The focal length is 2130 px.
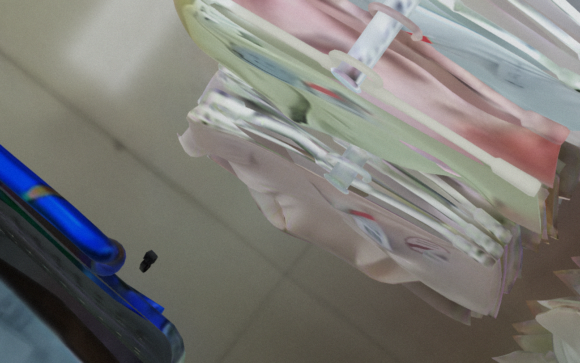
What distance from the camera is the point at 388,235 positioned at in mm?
1885

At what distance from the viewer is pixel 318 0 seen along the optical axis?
1525 mm

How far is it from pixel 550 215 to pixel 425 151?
0.351 m

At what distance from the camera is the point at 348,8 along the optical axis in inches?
58.10

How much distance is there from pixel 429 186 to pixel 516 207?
0.976 feet

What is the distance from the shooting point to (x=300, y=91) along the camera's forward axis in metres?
1.635

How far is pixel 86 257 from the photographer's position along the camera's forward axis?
6.821 ft

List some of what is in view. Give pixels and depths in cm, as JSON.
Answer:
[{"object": "pale green garment", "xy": [236, 31], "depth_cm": 150.0}]

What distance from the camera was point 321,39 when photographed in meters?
1.544

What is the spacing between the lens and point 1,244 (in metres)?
2.683

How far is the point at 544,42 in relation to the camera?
1514 mm

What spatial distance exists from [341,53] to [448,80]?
0.457 feet

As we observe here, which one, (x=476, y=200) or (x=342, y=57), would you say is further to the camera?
(x=476, y=200)

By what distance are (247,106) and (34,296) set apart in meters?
0.776

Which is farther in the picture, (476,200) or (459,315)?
(459,315)

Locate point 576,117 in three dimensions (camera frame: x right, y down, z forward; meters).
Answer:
(0.212, -0.047, 1.578)

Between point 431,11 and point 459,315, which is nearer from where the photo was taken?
point 431,11

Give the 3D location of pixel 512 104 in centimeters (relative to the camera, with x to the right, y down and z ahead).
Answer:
(15.3, -5.3, 146.8)
